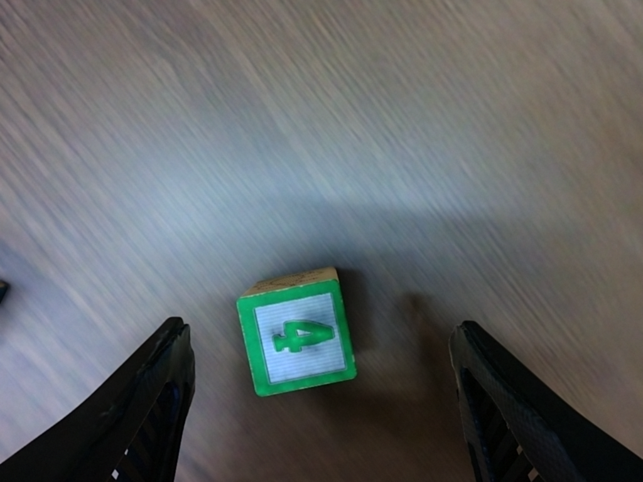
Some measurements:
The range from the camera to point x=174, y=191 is 13.6 cm.
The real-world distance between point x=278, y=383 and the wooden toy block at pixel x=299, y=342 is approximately 1.3 cm.
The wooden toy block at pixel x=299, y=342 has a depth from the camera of 10.7 cm.
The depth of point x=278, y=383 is 10.8 cm.
